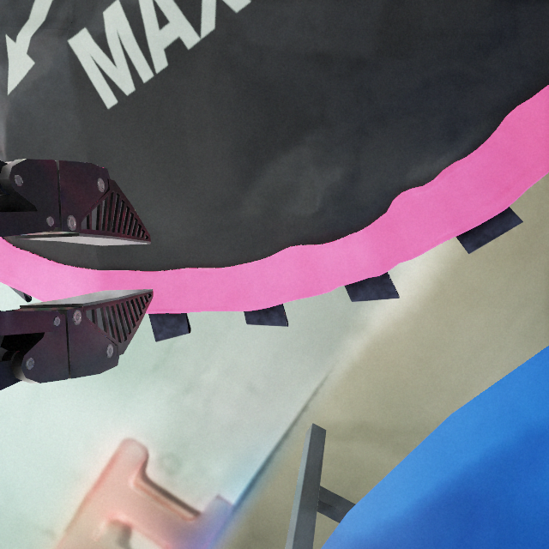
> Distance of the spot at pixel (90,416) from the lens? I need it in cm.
113.0 centimetres
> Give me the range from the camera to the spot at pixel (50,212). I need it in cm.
12.1 centimetres
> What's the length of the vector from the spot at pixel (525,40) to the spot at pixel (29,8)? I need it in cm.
28.6 centimetres
